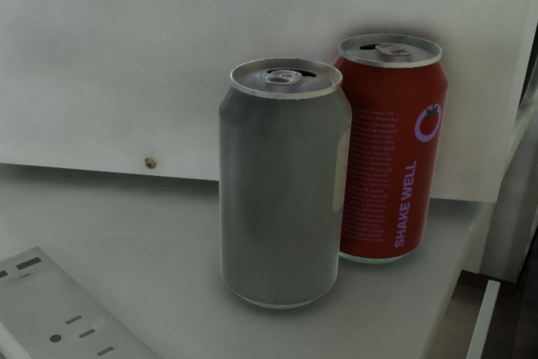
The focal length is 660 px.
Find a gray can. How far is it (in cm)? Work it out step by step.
Location: (300, 197)
Endpoints: (285, 57), (285, 308)
Size in pixels = 308 - 57 = 251 px
Actual size ≈ 13.0 cm
Depth = focal length · actual size / size in pixels = 660 · 13.0 / 251 = 34.2 cm
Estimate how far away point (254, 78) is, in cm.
32.2
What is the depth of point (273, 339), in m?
0.340
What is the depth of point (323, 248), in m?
0.340
